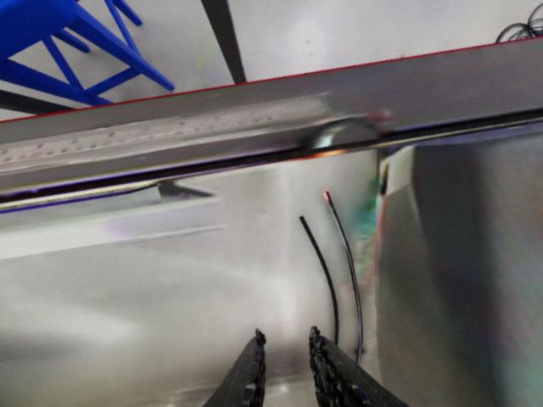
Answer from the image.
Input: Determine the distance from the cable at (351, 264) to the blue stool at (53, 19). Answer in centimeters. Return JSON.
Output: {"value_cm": 65}
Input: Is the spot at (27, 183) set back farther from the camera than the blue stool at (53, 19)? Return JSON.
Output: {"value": false}
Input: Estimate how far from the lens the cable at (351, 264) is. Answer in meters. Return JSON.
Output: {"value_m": 0.13}
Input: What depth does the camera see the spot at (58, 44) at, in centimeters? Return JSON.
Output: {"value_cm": 67}
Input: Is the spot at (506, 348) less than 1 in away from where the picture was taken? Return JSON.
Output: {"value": false}
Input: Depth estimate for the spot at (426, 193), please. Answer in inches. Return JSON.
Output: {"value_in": 3}
